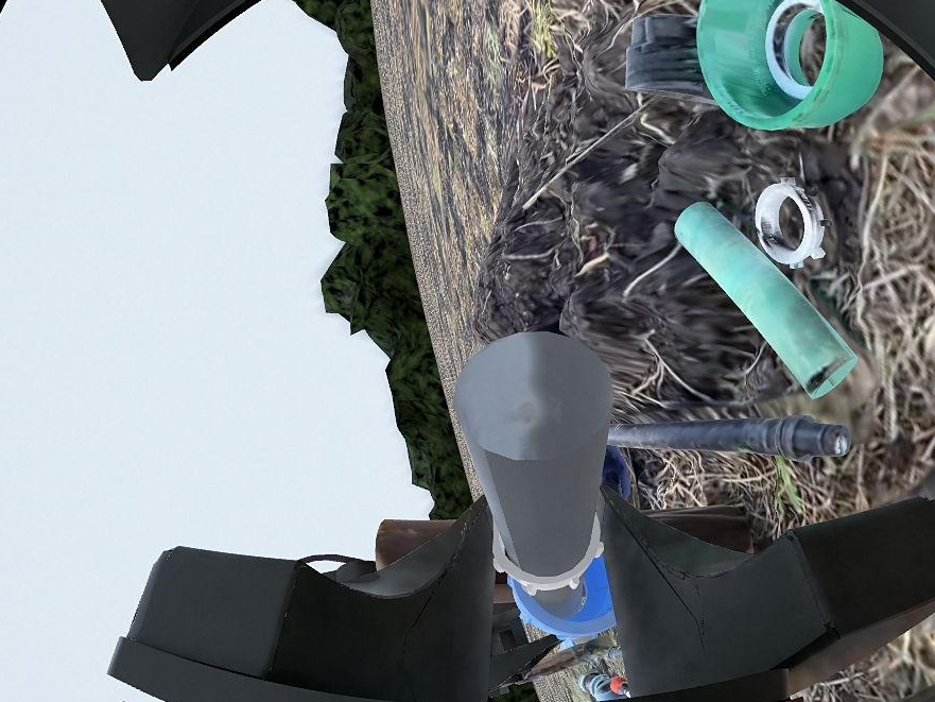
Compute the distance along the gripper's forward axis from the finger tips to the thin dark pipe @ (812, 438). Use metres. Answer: 0.021 m.
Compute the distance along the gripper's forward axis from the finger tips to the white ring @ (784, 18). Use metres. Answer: 0.093 m.
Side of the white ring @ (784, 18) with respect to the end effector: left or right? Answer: Right.
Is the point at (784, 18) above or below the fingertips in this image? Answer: Above.
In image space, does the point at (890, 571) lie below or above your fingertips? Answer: Below.
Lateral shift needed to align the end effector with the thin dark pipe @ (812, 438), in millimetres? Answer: 114 mm to the right.
